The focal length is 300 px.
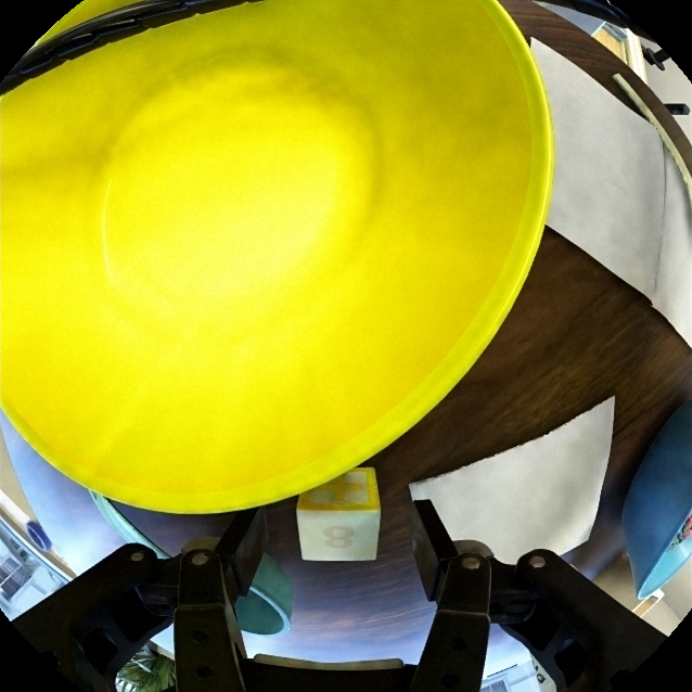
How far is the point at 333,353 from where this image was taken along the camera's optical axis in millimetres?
66

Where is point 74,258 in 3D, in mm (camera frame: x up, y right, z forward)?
(35, -109, 81)

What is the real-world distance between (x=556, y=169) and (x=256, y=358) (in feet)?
0.48

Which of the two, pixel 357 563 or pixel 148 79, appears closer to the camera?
pixel 148 79

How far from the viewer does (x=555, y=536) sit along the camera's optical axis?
13.1 centimetres

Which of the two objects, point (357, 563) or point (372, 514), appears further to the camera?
point (357, 563)

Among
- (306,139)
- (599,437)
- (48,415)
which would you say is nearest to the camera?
(48,415)

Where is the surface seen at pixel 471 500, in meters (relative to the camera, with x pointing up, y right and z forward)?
(-0.074, 0.060, 0.121)

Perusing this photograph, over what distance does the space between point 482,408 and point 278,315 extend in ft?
0.29

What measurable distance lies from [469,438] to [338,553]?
72 mm

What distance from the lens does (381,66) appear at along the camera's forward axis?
0.06 meters

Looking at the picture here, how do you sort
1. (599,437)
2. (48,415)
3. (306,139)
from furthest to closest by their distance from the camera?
1. (599,437)
2. (306,139)
3. (48,415)

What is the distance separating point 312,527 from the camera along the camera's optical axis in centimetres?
9.3

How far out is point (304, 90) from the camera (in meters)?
0.09

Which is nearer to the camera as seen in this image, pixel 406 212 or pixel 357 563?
pixel 406 212

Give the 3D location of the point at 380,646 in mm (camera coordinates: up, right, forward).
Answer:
(-253, 29, 160)

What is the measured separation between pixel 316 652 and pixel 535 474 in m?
0.24

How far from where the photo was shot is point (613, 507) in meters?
0.14

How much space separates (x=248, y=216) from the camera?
0.10 m

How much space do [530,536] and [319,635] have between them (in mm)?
172

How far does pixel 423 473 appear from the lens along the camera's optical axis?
0.12 metres

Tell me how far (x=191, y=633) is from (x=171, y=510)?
0.087 ft

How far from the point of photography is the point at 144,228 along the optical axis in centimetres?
9.5
